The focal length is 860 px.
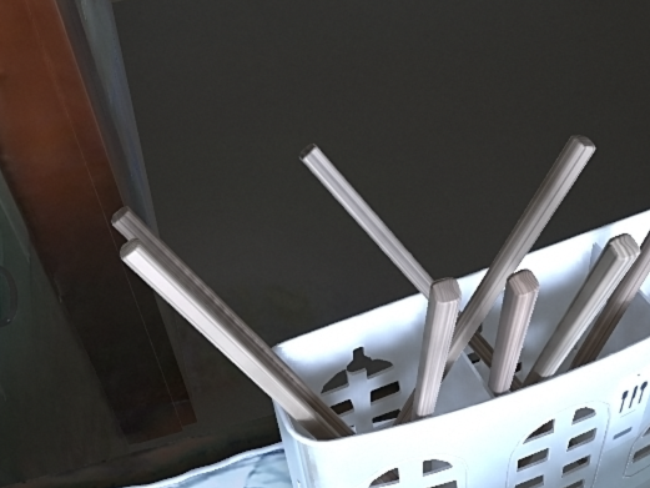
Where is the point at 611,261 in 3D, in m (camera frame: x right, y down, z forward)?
(0.075, 0.005, 0.226)

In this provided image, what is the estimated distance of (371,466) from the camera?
0.315 meters

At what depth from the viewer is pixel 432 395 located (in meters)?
0.284

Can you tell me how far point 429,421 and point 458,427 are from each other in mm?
16

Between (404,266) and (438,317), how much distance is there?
0.106 metres

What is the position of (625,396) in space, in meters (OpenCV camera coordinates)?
(0.119, 0.060, 0.342)

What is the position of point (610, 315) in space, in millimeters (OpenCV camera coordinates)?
(113, 28, 344)

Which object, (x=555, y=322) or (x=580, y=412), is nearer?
(x=555, y=322)

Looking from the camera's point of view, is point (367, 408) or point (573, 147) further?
point (367, 408)

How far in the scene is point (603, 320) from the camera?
1.137 ft

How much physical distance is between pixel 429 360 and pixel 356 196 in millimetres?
81

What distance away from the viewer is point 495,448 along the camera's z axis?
1.081 ft

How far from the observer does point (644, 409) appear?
14.09 inches

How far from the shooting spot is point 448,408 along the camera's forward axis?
367 mm

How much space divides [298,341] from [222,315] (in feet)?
0.147

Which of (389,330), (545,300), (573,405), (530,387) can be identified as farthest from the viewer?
(545,300)

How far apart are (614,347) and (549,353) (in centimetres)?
9.4

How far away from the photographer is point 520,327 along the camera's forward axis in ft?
0.801

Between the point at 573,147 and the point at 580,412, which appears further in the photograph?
the point at 580,412

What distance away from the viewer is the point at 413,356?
36.7cm

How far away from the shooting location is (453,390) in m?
0.352

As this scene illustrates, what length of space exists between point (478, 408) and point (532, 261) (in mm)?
79

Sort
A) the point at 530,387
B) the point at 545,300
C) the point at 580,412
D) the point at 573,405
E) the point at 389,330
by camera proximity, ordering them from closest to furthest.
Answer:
the point at 530,387, the point at 573,405, the point at 389,330, the point at 545,300, the point at 580,412
